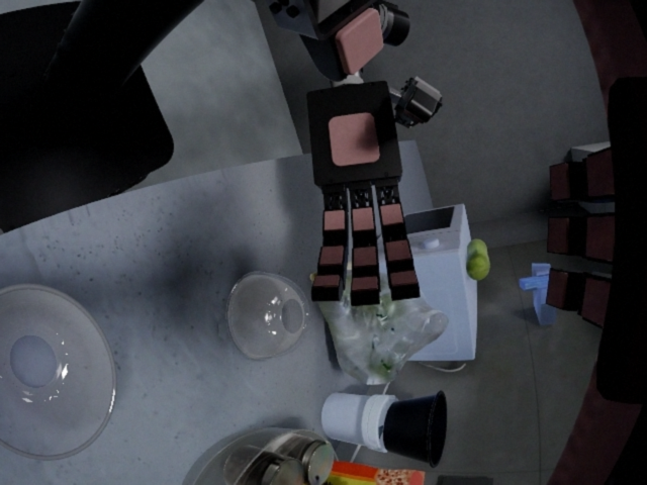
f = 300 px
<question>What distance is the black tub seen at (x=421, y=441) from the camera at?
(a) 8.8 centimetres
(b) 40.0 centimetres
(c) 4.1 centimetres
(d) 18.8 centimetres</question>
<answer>(b)</answer>
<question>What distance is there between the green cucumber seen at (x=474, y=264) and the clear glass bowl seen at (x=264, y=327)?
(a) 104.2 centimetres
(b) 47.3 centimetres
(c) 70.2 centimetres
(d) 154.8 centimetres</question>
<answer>(b)</answer>
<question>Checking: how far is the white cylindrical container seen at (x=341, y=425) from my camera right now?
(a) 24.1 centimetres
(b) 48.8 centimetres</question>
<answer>(b)</answer>
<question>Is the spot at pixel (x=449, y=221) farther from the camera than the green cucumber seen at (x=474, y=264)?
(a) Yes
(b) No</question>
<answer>(a)</answer>
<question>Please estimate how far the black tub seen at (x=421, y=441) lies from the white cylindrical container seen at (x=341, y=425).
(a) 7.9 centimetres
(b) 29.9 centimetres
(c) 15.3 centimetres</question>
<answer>(c)</answer>
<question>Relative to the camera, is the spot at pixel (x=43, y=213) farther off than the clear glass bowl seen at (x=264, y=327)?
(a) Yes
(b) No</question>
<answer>(a)</answer>
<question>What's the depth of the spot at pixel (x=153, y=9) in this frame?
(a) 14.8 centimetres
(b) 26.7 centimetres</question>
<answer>(b)</answer>
